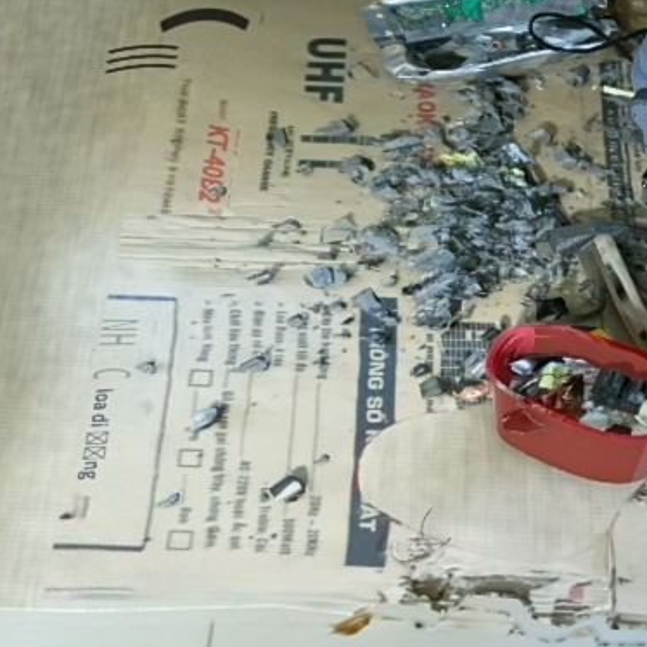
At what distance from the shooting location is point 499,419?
6.944 ft

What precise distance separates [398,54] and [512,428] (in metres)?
0.641

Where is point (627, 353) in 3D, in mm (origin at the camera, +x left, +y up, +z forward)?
(-310, -31, 2115)

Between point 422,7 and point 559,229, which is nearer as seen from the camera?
point 559,229

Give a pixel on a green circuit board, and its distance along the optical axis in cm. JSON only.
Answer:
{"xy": [459, 11], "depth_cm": 256.6}

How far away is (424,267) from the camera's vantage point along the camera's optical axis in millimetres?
2302

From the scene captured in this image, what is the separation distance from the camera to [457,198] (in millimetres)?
2374

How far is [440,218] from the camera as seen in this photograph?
92.65 inches

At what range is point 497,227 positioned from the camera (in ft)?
7.688

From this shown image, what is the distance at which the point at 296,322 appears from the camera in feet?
7.388

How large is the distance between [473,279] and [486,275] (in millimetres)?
22

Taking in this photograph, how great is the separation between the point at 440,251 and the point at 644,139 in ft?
1.331

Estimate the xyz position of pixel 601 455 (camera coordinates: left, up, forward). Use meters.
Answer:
(-0.277, -0.132, 2.060)

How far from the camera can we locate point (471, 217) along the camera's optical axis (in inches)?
92.38

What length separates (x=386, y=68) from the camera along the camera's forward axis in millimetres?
2546

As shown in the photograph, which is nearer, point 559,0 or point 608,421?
point 608,421

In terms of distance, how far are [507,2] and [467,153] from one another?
0.828 feet

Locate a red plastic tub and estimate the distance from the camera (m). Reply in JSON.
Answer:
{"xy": [604, 464], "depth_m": 2.069}

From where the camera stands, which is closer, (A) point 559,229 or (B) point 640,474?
(B) point 640,474

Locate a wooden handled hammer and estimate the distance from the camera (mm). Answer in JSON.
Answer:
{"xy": [580, 237], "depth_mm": 2308}
